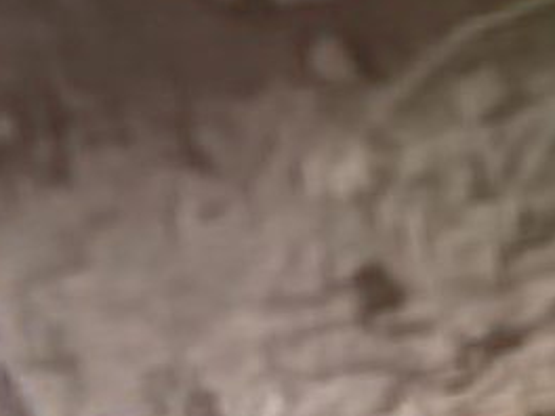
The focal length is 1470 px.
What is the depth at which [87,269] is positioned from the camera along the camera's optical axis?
30.6 centimetres

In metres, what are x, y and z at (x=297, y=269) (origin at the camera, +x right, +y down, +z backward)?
(0.004, 0.013, -0.303)

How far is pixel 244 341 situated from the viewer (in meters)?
0.307

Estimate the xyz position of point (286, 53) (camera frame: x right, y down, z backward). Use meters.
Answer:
(0.002, -0.031, -0.295)

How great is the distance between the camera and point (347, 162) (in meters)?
0.299

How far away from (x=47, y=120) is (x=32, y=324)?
4.3 cm

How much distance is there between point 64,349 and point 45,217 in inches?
1.10

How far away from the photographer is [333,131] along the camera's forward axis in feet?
0.975

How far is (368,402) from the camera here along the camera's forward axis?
309 millimetres

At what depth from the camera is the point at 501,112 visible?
29.4 cm

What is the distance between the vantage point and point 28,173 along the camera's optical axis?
304mm

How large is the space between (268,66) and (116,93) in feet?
0.102

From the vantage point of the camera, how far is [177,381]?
0.310 m

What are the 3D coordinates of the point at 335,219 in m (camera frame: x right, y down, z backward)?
(0.012, 0.002, -0.302)

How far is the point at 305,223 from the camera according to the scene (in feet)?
0.991
